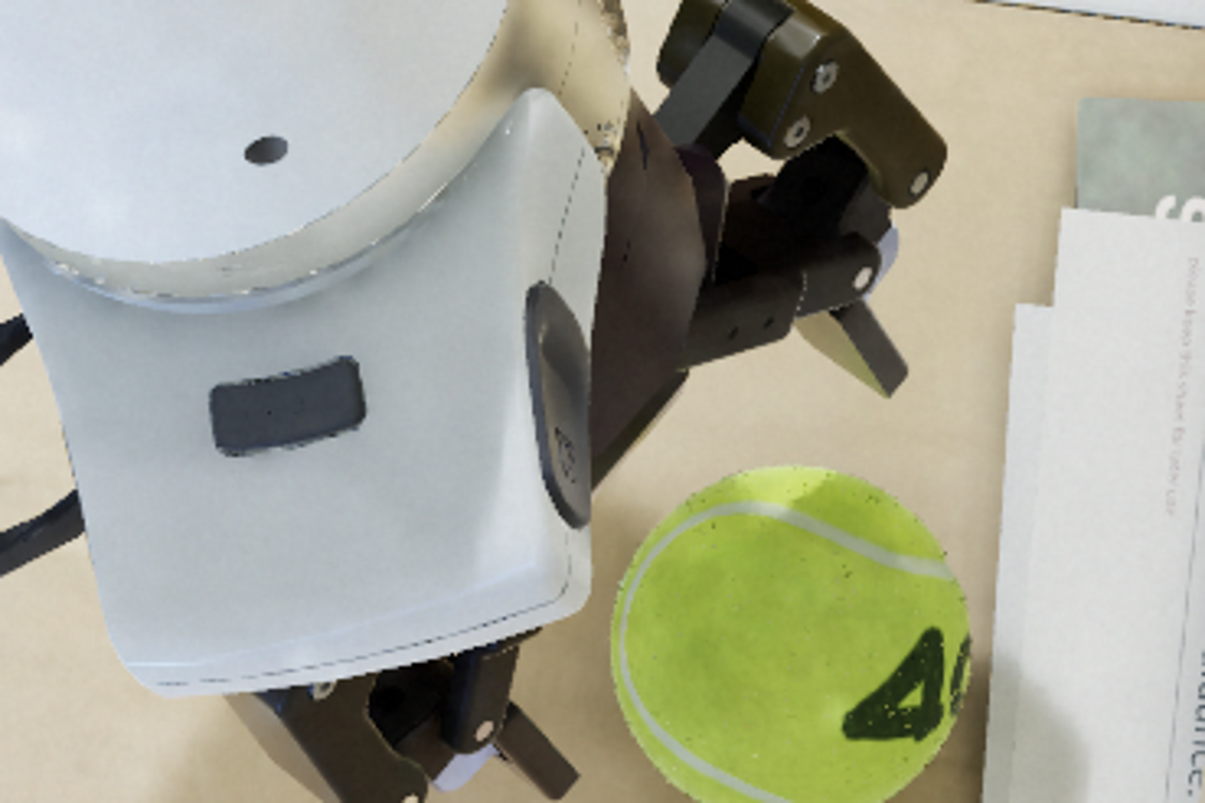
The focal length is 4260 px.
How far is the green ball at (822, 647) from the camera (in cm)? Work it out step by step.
Physical size ≈ 6.7 cm
Opposite edges: (611, 647), (972, 647)
Size in the image = 972 - 611 = 361 px
Depth = focal length × physical size / size in the image = 4260 × 6.7 / 361 = 79.1 cm
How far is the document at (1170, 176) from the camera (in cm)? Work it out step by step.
Physical size ≈ 2.4 cm
Opposite edges: (1168, 218), (1176, 101)
Size in the image = √((1176 - 1168)² + (218 - 101)²) = 117 px
Depth = focal length × physical size / size in the image = 4260 × 2.4 / 117 = 87.4 cm
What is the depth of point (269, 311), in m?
0.561
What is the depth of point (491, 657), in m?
0.699
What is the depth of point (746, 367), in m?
0.834
